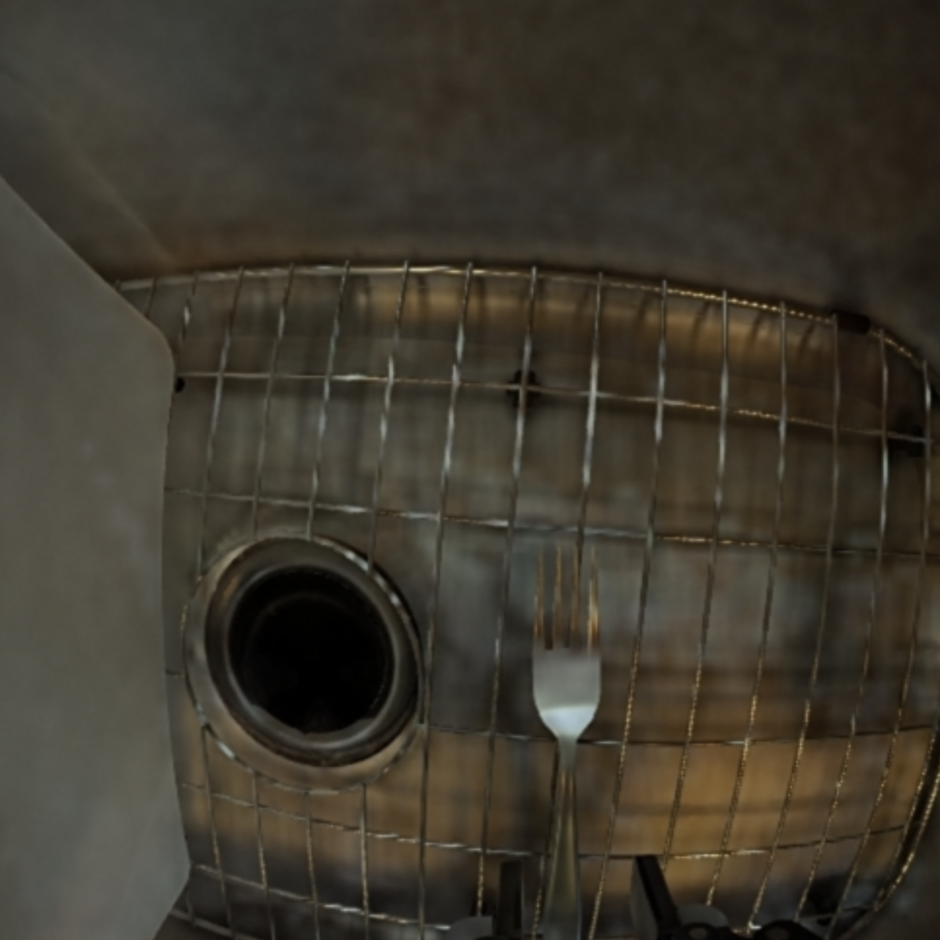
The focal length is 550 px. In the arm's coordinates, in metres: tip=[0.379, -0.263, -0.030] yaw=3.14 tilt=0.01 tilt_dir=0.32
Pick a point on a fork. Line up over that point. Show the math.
Fork: pixel (567, 697)
Spot straight below the gripper: (568, 808)
Error right in the picture ≈ -0.001 m
Error up in the picture ≈ 0.044 m
Picture right, in the arm's axes = (cos(yaw), sin(yaw)) = (cos(3.14), sin(3.14)) = (-1.000, 0.002)
Picture up, in the arm's axes = (-sin(yaw), cos(yaw)) = (-0.002, -1.000)
Move = error right * picture right + error up * picture up = -0.001 * (-1.000, 0.002) + 0.044 * (-0.002, -1.000) = (0.001, -0.044) m
Goal = tip + move = (0.379, -0.263) + (0.001, -0.044) = (0.380, -0.307) m
Length of the move = sqrt(0.001^2 + (-0.044)^2) = 0.044 m
Lined up to begin with (within 0.02 m)? 0.044 >= 0.02, so no
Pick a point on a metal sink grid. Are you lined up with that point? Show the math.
Metal sink grid: pixel (526, 392)
Spot straight below the gripper: (568, 808)
Error right in the picture ≈ -0.016 m
Error up in the picture ≈ 0.161 m
Picture right, in the arm's axes = (cos(yaw), sin(yaw)) = (cos(3.14), sin(3.14)) = (-1.000, 0.002)
Picture up, in the arm's axes = (-sin(yaw), cos(yaw)) = (-0.002, -1.000)
Move = error right * picture right + error up * picture up = -0.016 * (-1.000, 0.002) + 0.161 * (-0.002, -1.000) = (0.016, -0.161) m
Goal = tip + move = (0.379, -0.263) + (0.016, -0.161) = (0.395, -0.424) m
Length of the move = sqrt(0.016^2 + (-0.161)^2) = 0.162 m
Lined up (within 0.02 m)? 0.162 >= 0.02, so no
